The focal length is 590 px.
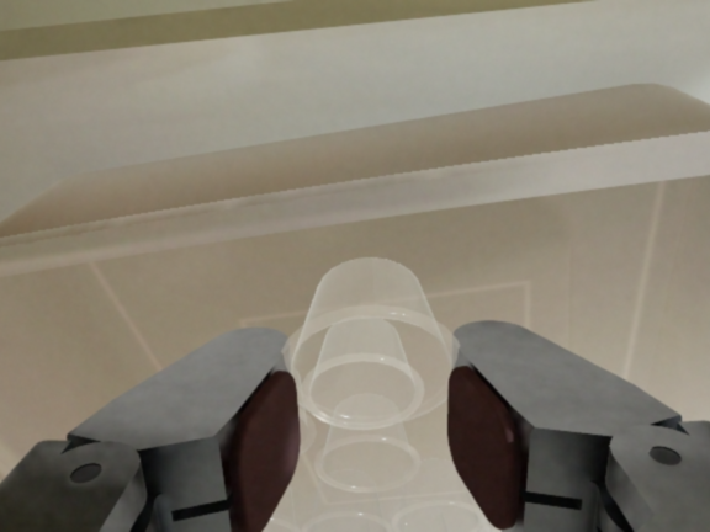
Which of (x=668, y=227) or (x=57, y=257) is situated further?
(x=668, y=227)

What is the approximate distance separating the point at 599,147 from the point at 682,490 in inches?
2.54

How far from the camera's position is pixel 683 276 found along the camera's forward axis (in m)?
0.207

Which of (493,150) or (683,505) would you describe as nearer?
(683,505)

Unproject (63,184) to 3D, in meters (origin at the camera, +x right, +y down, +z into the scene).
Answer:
(-0.088, -0.025, 0.182)

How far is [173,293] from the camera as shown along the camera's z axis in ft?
0.738

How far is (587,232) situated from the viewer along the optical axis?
20.6 centimetres

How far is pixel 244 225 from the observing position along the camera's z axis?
12.5 centimetres

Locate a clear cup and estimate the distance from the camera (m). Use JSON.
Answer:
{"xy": [376, 324], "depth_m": 0.176}

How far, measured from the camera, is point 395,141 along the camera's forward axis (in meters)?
0.161

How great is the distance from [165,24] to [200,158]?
4.9 cm

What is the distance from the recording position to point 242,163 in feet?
0.551

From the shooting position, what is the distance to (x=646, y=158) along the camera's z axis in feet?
0.375

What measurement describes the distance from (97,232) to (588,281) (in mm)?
172

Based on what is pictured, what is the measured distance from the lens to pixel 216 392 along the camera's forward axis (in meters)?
0.127

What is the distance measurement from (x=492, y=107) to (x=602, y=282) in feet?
0.296

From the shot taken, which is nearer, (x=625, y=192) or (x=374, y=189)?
(x=374, y=189)

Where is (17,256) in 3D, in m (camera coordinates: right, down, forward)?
(-0.073, -0.002, 0.130)
